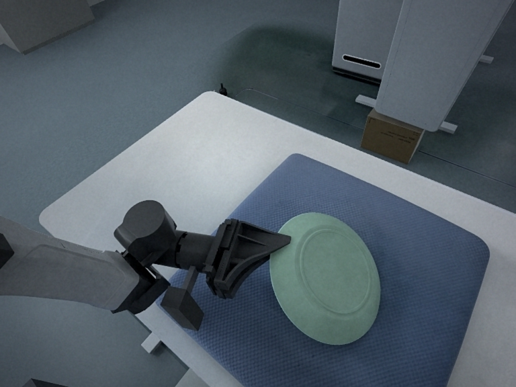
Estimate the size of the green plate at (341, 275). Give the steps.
True size: about 19.8 cm
Opposite edges: (294, 217), (355, 340)
Apparent size = sqrt((355 - 294)^2 + (340 - 217)^2) = 137 px
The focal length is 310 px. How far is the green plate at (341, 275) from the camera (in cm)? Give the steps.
Distance = focal length * true size / apparent size = 310 * 19.8 / 137 = 44.8 cm
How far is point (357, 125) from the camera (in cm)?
213.9
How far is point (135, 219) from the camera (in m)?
0.40
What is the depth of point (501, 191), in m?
1.71
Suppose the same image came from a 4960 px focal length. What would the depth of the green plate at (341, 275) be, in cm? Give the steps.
Distance = focal length * true size / apparent size = 4960 * 19.8 / 137 = 716.8 cm
